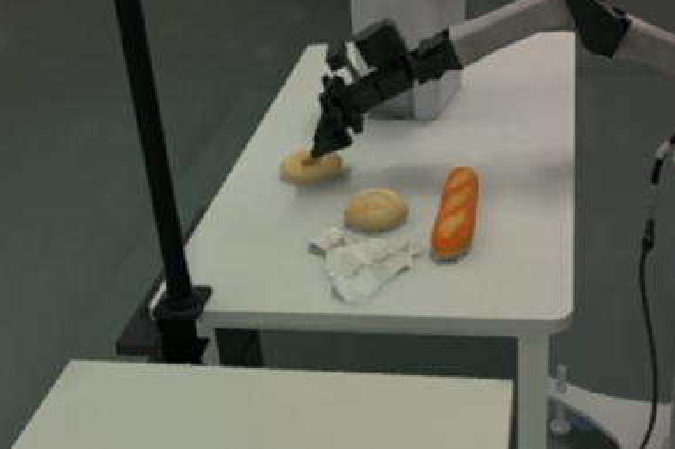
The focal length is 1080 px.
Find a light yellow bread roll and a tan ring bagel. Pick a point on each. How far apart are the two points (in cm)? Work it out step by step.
Light yellow bread roll: at (378, 206), depth ≈ 170.6 cm
Tan ring bagel: at (305, 171), depth ≈ 189.5 cm
Offset across the image ≈ 12.3 cm
Depth offset = 189.5 − 170.6 = 18.9 cm
Total distance = √(offset across the image² + depth offset²) = √(12.3² + 18.9²) = 22.5 cm
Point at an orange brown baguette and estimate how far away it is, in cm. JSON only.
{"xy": [459, 222], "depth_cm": 161.8}
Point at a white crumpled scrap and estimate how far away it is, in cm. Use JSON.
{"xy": [360, 264], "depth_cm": 159.8}
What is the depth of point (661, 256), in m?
2.944
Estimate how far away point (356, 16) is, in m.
2.014
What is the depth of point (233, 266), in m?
1.684
